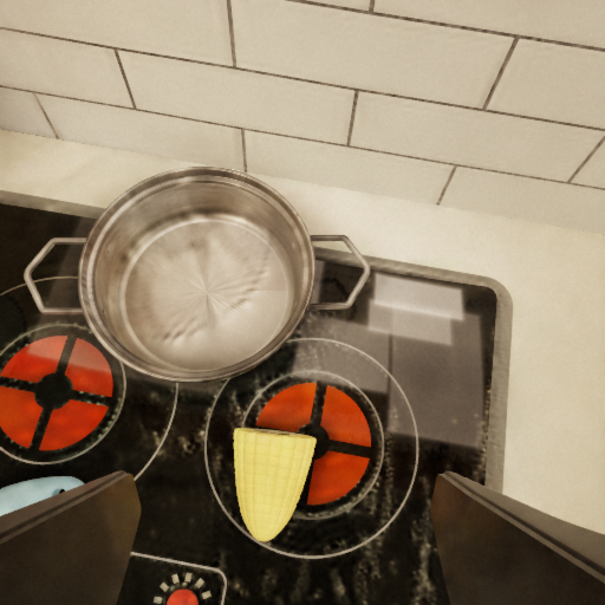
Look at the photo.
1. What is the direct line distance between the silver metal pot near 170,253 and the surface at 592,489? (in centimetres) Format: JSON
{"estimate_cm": 21.5}
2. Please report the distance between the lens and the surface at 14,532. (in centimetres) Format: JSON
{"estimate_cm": 6.8}
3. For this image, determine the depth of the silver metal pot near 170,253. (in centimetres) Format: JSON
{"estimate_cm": 27.7}
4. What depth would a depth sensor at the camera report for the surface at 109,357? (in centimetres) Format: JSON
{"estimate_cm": 26.0}
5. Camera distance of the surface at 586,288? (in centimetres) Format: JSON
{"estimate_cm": 28.3}
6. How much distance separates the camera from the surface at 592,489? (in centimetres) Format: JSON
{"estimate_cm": 25.0}
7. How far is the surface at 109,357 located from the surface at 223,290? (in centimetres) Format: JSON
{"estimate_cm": 5.9}
